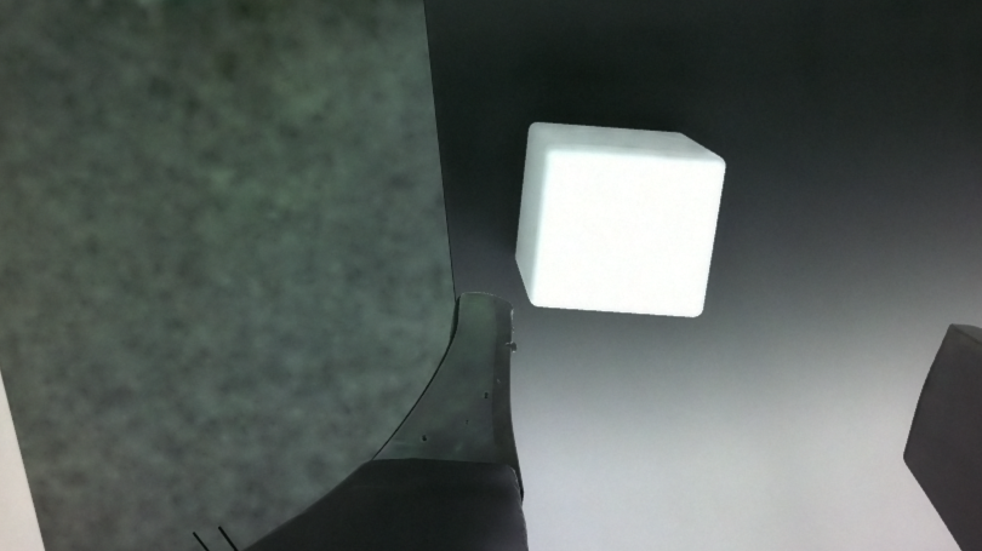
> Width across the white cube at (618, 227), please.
about 0.038 meters
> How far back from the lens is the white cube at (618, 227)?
about 0.154 meters
